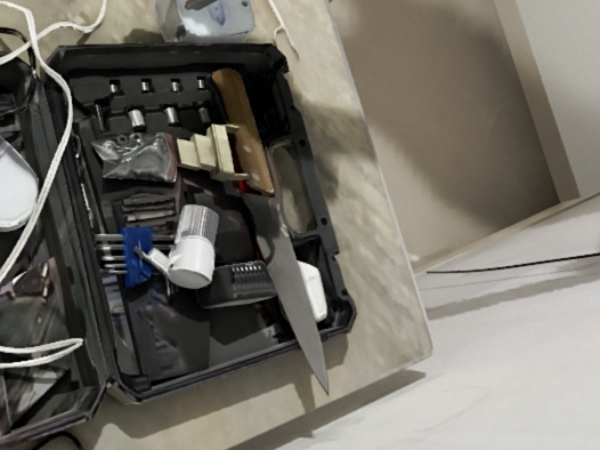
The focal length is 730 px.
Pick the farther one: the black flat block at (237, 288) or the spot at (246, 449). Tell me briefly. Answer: Farther: the spot at (246, 449)
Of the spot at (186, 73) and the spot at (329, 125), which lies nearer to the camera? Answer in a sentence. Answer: I'd say the spot at (186, 73).
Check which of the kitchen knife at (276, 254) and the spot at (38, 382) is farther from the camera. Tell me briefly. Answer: The kitchen knife at (276, 254).
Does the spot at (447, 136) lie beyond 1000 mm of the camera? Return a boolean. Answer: True
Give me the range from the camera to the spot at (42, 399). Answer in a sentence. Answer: It's roughly 588 mm from the lens.
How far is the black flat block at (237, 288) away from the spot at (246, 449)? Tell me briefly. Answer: Roughly 225 mm in a straight line.
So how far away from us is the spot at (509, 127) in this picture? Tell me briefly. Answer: 2407 mm, roughly.
